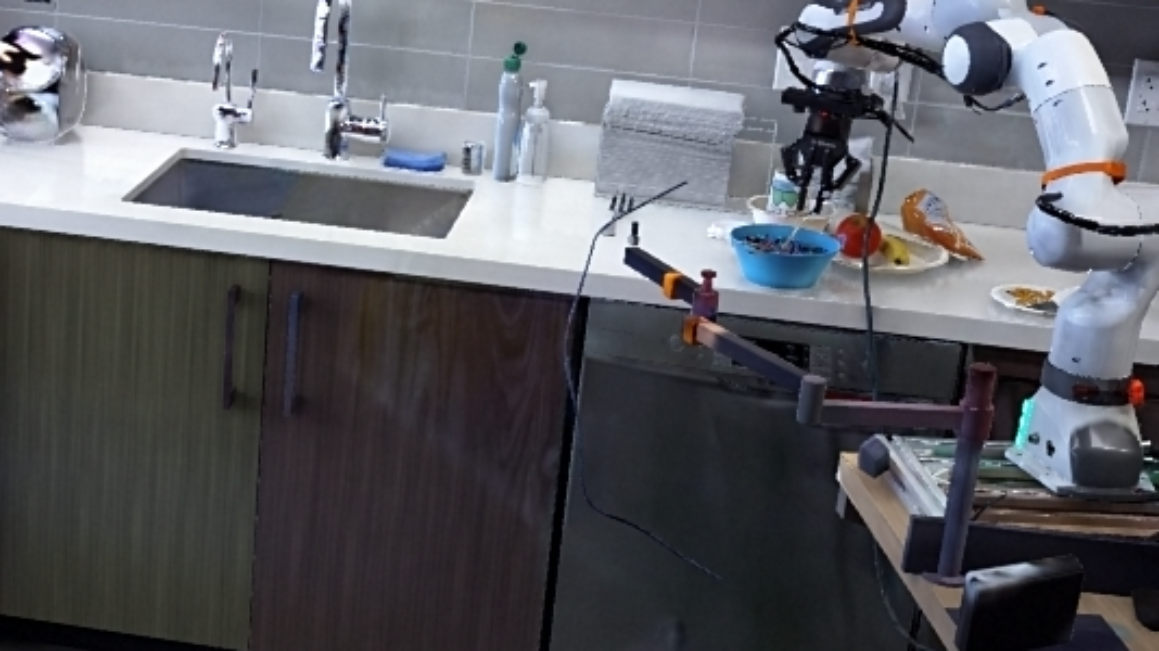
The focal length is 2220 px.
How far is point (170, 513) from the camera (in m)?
3.888
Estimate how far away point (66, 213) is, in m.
3.729
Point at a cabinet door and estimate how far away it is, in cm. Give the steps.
Position in the image: (393, 480)
Endpoints: (260, 460), (555, 493)
Apparent span = sqrt((555 - 260)**2 + (493 - 460)**2) = 297 px
Actual span ~ 50.7 cm
Distance = focal length * actual span / apparent span = 2220 * 50.7 / 297 = 379.0 cm
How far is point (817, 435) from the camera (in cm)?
359.1
